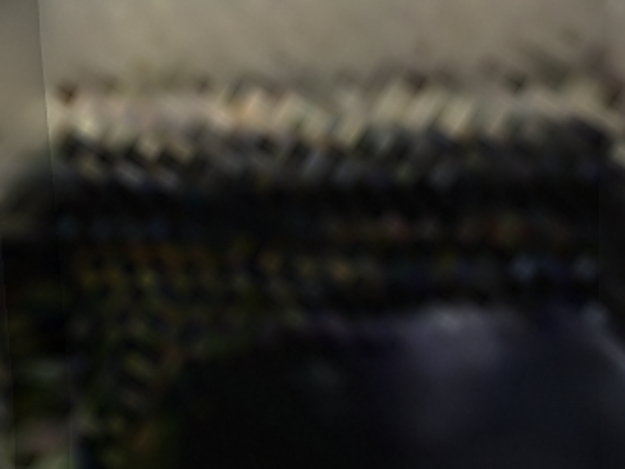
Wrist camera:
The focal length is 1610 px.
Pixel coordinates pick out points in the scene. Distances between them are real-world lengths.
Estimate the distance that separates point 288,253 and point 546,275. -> 1.1in
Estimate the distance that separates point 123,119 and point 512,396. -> 2.1in
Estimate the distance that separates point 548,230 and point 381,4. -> 1.2in
